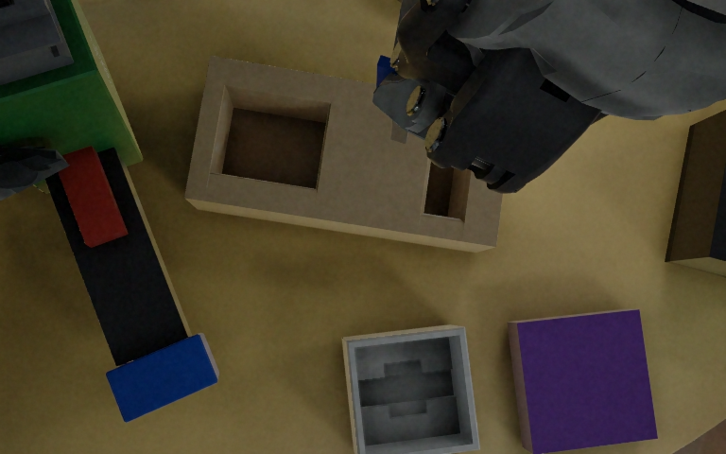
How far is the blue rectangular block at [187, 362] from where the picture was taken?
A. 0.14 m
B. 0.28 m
B.
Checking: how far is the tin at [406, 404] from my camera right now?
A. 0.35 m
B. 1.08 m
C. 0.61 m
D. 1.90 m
A.
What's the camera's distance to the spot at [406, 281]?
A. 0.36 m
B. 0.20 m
A.
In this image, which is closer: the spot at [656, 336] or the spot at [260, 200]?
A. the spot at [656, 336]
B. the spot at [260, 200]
B.
